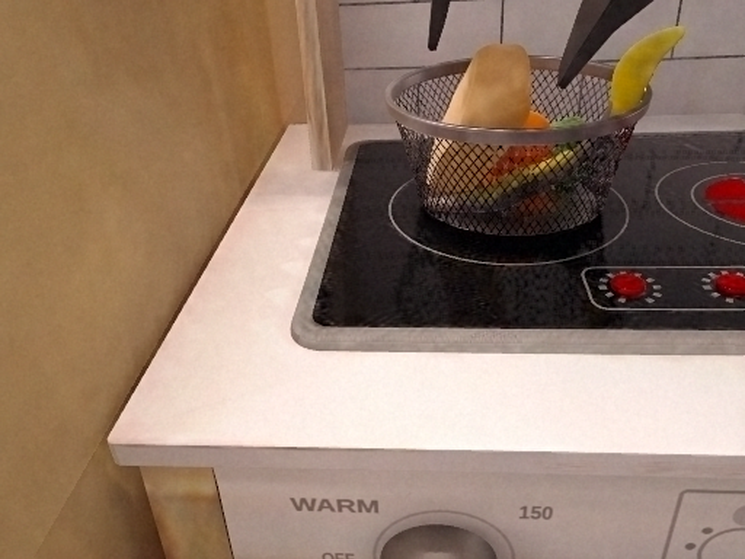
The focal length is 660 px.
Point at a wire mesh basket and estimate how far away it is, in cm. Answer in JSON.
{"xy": [536, 211], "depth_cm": 29.0}
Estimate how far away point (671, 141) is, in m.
0.36
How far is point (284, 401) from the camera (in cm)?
20.7
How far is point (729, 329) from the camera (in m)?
0.22
